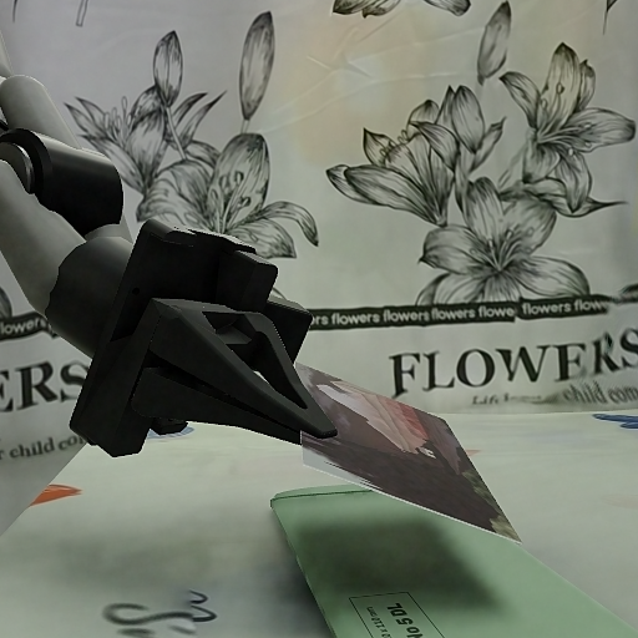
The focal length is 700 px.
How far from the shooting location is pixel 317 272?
0.72 metres

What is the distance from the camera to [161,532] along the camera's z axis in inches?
14.93

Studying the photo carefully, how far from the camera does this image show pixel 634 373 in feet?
2.55

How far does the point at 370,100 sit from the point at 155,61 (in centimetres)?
21.9

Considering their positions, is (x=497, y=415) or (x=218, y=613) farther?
(x=497, y=415)

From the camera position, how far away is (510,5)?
2.414ft

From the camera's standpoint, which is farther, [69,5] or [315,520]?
[69,5]

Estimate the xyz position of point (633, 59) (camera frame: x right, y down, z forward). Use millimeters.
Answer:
(329, -271, 731)

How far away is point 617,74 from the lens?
735 millimetres

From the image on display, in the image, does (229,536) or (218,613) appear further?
(229,536)

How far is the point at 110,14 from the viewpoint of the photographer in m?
0.71

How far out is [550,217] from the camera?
0.77m

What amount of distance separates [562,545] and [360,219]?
0.43 meters

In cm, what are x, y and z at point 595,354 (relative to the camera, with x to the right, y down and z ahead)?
(30.1, 3.9, 75.5)

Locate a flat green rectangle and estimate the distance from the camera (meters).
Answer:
(398, 631), 0.246 meters

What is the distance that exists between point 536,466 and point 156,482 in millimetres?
278

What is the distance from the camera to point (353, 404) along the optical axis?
0.34 meters

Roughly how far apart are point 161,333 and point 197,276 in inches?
1.97
